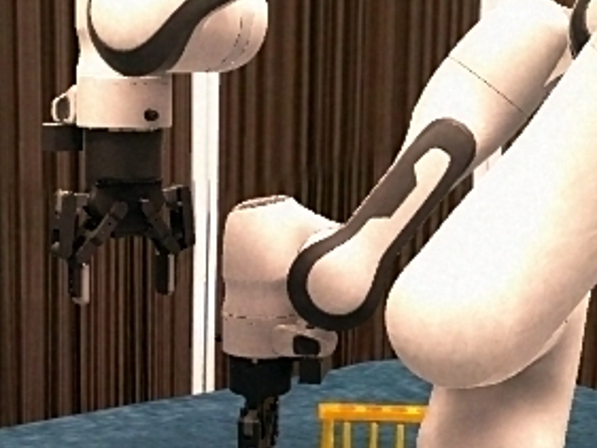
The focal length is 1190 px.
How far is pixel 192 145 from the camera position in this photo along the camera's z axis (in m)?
2.00

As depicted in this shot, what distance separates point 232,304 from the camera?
1.35m

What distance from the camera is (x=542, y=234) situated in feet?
2.73

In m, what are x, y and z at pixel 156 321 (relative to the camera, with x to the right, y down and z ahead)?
(-0.238, 0.164, 1.980)

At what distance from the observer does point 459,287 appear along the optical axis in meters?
0.81

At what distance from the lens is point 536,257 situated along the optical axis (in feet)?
2.72

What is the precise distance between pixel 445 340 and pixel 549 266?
8.9cm

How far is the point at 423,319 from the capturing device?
0.82m

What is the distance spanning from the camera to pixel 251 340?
1341mm

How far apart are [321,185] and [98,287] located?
1.481 feet

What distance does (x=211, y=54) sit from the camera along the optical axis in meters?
0.99

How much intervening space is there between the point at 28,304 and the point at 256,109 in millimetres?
542

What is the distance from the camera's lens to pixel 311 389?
6.242 feet

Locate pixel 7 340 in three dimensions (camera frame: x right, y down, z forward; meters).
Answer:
(-0.428, 0.172, 1.720)

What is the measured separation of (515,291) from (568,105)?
5.37 inches

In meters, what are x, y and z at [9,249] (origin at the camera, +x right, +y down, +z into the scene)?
(-0.421, 0.037, 1.709)
